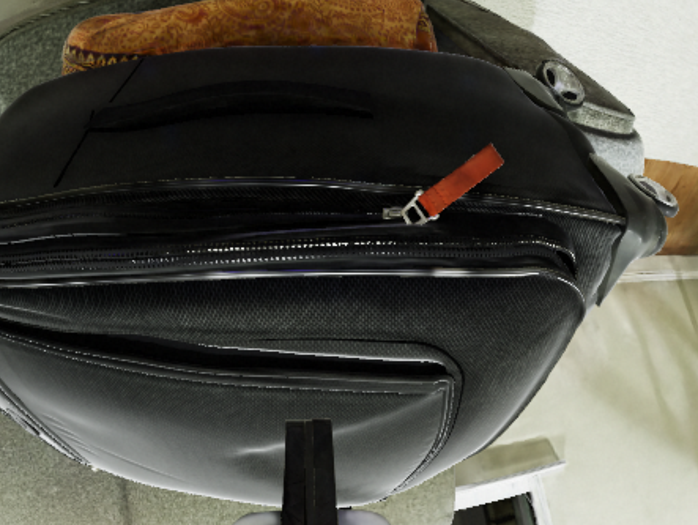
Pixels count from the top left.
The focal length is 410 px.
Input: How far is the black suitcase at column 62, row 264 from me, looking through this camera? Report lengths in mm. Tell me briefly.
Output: 148 mm from the camera.
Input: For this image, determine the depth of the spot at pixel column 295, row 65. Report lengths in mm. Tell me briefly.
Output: Its depth is about 268 mm.
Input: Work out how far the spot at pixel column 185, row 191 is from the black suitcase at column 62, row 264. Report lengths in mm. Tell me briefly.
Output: It comes to 64 mm.
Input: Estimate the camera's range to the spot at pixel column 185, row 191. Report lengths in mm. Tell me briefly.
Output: It's roughly 165 mm from the lens.
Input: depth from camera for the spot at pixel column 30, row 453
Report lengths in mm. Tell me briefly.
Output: 591 mm or so.
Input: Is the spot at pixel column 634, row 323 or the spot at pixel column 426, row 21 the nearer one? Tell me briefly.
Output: Should be the spot at pixel column 426, row 21.
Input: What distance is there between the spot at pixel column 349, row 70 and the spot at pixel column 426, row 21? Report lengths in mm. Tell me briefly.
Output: I'd say 130 mm.
